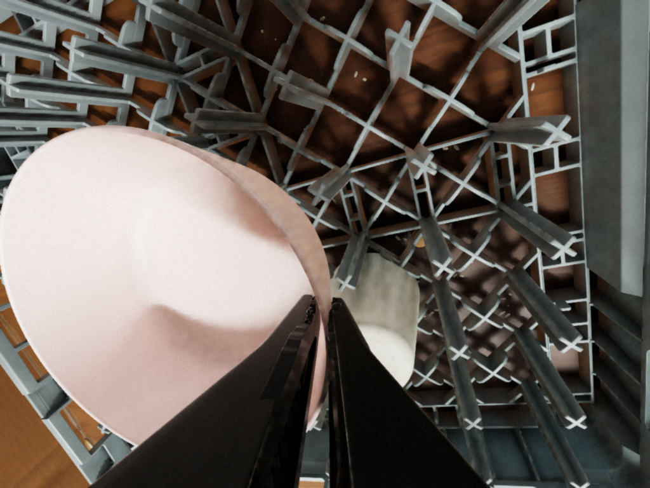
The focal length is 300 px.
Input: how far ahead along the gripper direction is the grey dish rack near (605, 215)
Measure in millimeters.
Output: 94
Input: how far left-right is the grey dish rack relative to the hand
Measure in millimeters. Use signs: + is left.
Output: -161
